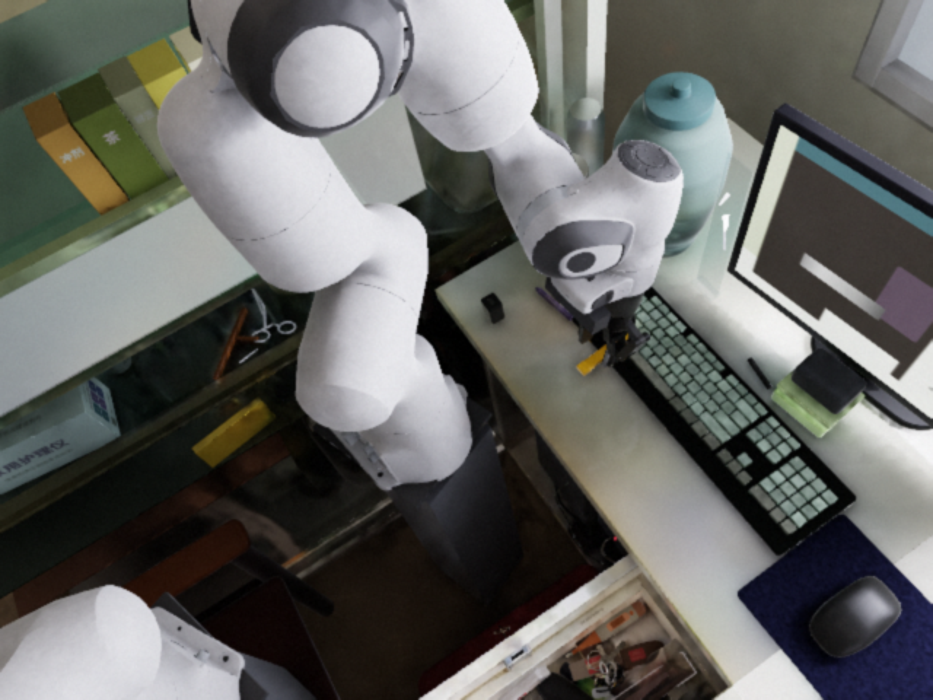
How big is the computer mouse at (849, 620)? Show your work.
Actual span ≈ 10.5 cm
Edges: (820, 646), (887, 589)
Span in pixels = √((887 - 820)² + (646 - 589)²) = 88 px
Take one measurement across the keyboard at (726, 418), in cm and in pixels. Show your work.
Actual span ≈ 12.8 cm
Edges: (689, 455), (754, 392)
Span in pixels = √((754 - 689)² + (455 - 392)²) = 91 px
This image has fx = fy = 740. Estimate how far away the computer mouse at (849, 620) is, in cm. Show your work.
Distance = focal length × actual span / span in pixels = 740 × 10.5 / 88 = 88.3 cm
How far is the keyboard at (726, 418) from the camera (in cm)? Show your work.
Distance = focal length × actual span / span in pixels = 740 × 12.8 / 91 = 104.1 cm
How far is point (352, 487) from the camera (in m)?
1.78
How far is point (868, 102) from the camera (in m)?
1.26
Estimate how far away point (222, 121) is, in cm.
51.4
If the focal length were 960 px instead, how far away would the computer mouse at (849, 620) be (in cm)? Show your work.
Distance = focal length × actual span / span in pixels = 960 × 10.5 / 88 = 114.5 cm
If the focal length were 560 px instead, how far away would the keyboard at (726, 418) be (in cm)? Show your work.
Distance = focal length × actual span / span in pixels = 560 × 12.8 / 91 = 78.8 cm
